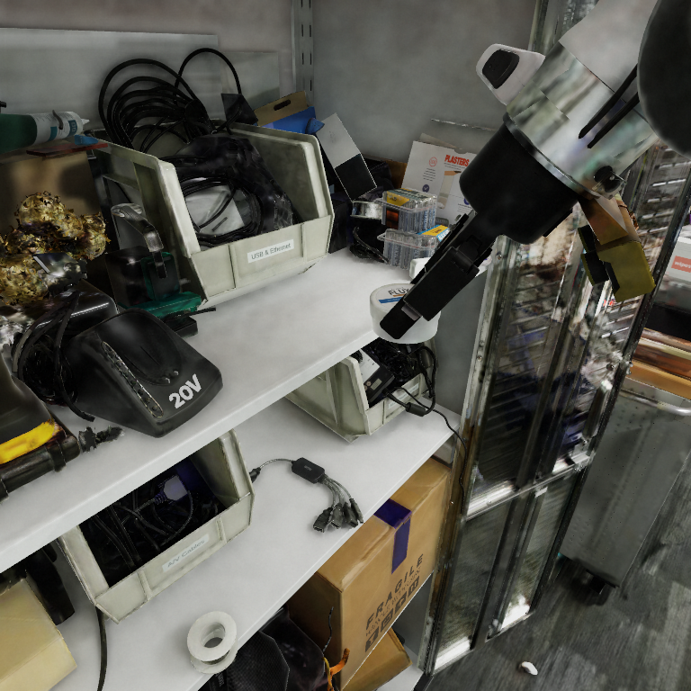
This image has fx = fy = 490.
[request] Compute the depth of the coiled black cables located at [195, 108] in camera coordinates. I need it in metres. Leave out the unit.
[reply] 0.652
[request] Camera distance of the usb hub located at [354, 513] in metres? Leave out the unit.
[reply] 0.708
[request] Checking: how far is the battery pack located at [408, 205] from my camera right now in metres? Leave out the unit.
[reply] 0.657
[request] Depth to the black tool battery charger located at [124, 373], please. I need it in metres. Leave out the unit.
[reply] 0.378
